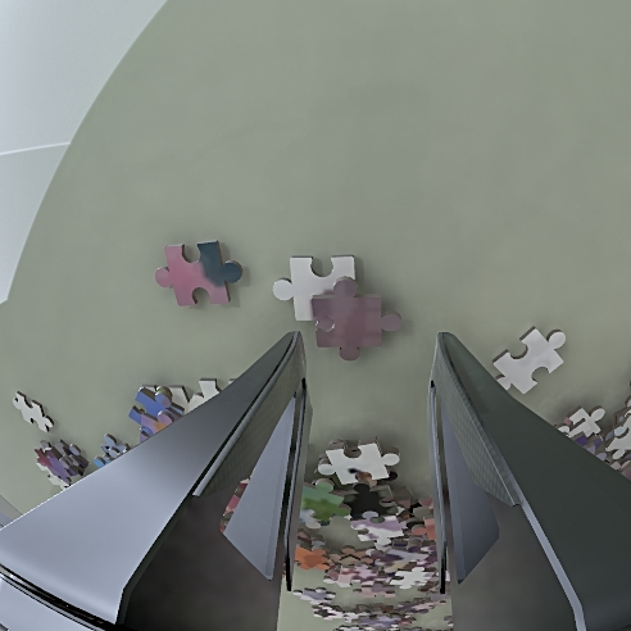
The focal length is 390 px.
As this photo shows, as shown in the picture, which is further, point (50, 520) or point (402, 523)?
point (402, 523)

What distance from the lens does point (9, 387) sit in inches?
6.20

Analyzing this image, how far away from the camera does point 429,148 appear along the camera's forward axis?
8.8 cm

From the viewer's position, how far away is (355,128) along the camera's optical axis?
0.289ft

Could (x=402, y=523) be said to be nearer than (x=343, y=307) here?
No

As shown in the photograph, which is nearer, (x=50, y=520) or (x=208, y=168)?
(x=50, y=520)

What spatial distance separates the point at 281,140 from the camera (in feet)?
0.302

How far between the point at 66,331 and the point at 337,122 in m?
0.124

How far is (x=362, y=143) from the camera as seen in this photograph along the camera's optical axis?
3.53 inches

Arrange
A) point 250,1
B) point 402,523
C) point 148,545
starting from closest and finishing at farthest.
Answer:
point 148,545 → point 250,1 → point 402,523

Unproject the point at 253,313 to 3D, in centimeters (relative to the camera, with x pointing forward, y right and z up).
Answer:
(11.5, -1.8, 0.0)

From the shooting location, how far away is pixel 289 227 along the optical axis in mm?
102

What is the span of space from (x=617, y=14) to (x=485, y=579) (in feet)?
0.447

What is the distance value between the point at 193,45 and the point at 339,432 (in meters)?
0.128

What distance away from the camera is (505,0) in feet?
0.217

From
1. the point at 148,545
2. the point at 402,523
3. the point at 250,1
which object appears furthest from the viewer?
the point at 402,523

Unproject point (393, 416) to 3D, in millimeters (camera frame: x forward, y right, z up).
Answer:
(126, 25, -34)

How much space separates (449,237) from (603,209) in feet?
0.157

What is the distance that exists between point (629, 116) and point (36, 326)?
219mm

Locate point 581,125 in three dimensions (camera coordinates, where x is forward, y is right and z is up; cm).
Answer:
(7.7, 7.0, 4.9)

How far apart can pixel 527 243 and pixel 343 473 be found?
97mm

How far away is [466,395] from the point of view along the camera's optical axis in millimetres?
65

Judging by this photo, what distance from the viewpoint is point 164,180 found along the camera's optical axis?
101mm
